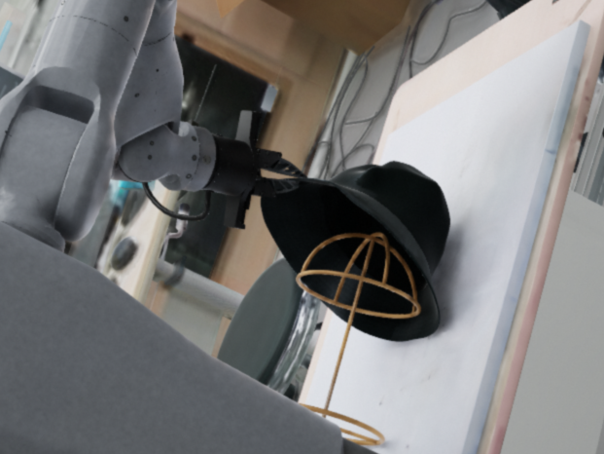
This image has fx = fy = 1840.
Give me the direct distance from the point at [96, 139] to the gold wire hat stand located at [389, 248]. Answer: The direct distance between the point at [96, 139] and the gold wire hat stand located at [389, 248] works out to 2.2 feet.
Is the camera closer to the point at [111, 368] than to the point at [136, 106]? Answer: Yes
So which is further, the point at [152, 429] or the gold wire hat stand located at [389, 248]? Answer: In this photo, of the point at [152, 429] and the gold wire hat stand located at [389, 248], the more distant one is the gold wire hat stand located at [389, 248].
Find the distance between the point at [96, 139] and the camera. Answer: The range from the camera to the point at [96, 139] is 5.6 feet.
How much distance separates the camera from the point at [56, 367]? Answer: The point at [56, 367] lies at roughly 5.3 feet from the camera.
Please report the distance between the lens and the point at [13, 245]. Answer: Looking through the camera, the point at [13, 245] is about 5.4 feet away.
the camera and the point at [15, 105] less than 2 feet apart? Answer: No
